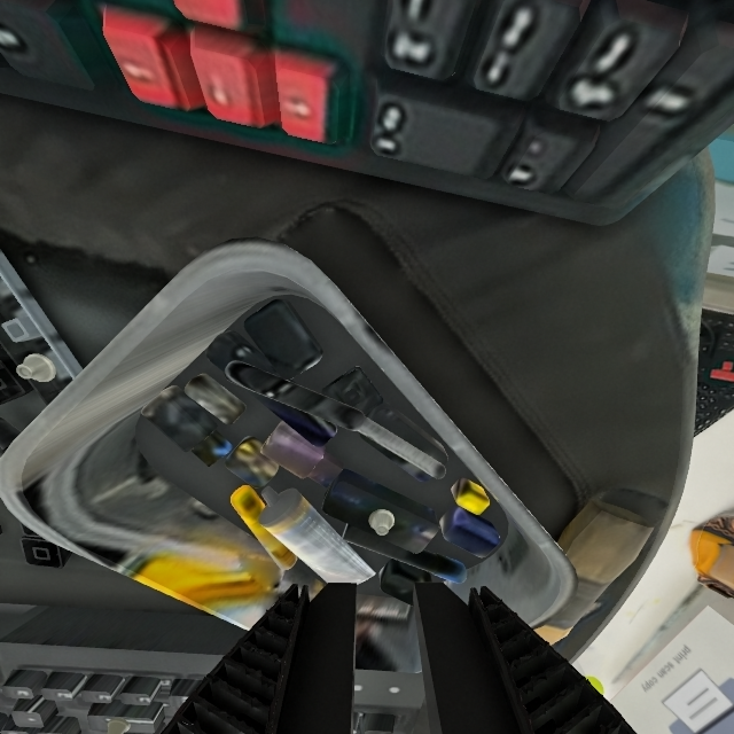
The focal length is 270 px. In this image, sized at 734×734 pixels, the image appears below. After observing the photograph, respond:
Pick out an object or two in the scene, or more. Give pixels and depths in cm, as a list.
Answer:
- small rounded block [226, 408]: 10.3 cm
- white tube [332, 554]: 12.1 cm
- dark cylinder [413, 524]: 11.7 cm
- black rounded block [278, 320]: 9.2 cm

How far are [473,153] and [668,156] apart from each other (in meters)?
0.045

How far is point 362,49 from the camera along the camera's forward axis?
60mm

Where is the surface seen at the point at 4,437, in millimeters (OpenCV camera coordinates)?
(-141, 27, 105)

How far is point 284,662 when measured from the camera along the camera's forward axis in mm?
60

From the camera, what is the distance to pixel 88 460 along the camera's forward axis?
0.324 feet

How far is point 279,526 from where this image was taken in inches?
4.24

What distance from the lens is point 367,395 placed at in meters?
0.107

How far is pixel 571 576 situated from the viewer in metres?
0.101

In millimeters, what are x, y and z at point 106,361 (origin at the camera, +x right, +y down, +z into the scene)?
(-70, -1, 73)

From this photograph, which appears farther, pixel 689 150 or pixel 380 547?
pixel 380 547

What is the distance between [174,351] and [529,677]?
12.9 centimetres

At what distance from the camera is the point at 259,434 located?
0.114 meters

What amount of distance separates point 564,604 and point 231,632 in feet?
0.521

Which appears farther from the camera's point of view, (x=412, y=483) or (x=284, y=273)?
(x=412, y=483)

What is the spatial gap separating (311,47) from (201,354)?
0.095 metres

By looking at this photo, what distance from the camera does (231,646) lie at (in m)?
0.136

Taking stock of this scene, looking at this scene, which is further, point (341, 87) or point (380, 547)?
point (380, 547)
